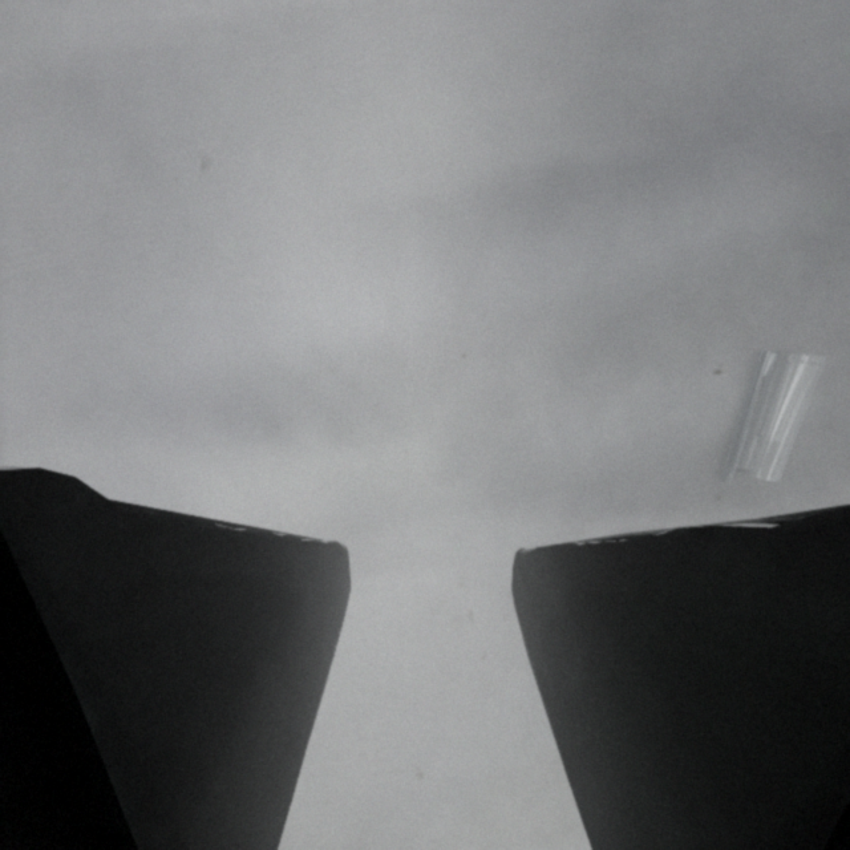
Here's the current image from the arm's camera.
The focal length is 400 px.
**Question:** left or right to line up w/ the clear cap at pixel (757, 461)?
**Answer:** right

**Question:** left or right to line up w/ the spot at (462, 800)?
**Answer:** right

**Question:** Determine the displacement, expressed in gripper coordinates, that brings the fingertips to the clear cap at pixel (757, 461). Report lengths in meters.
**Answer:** right: 0.104 m / down: 0.011 m / forward: 0.049 m

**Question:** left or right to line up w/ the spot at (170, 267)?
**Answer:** left

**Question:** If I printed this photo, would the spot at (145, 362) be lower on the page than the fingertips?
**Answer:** no

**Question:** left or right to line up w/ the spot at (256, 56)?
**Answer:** left

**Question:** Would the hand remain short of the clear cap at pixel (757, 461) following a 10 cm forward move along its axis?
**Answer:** no

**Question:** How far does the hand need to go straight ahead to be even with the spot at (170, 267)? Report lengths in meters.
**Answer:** 0.068 m

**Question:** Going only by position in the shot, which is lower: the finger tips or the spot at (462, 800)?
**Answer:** the spot at (462, 800)

